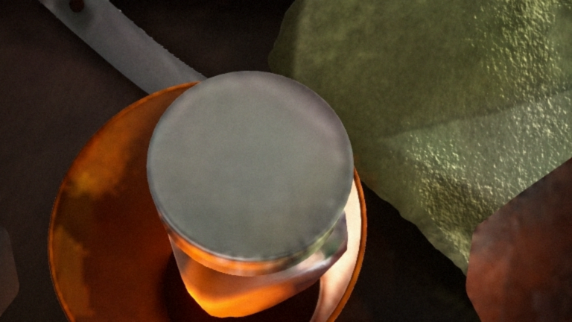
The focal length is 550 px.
camera range to the spot at pixel column 243, row 122 = 4.4 in
camera depth of the spot at pixel column 143, row 263 = 7.4 in
front-most of the spot at pixel column 261, row 291, the spot at pixel column 348, row 87 = the spot at pixel column 261, row 291
range the spot at pixel column 243, row 122 to the spot at pixel column 261, row 291 = 1.7 in
depth to the spot at pixel column 141, row 7 = 10.3 in
distance between the spot at pixel column 141, row 7 and the spot at pixel column 349, row 197 = 6.6 in
